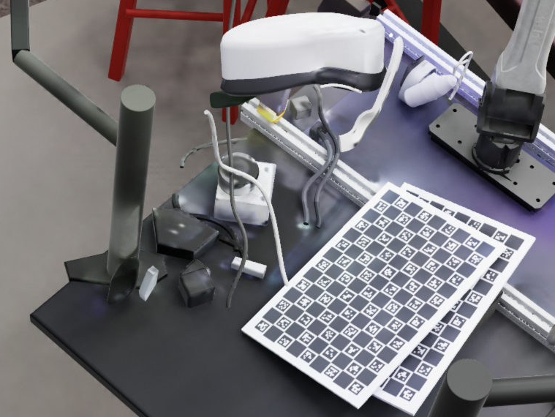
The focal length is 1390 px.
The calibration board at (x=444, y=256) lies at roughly 1.82 meters from the camera.
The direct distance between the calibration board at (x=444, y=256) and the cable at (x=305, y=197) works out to 0.22 meters.
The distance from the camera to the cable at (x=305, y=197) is 1.92 meters.
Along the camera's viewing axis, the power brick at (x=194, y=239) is 1.85 meters out.
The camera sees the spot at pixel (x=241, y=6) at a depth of 3.20 meters.
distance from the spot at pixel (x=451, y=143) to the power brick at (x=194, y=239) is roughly 0.40 meters
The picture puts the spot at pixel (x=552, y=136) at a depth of 2.00 meters.
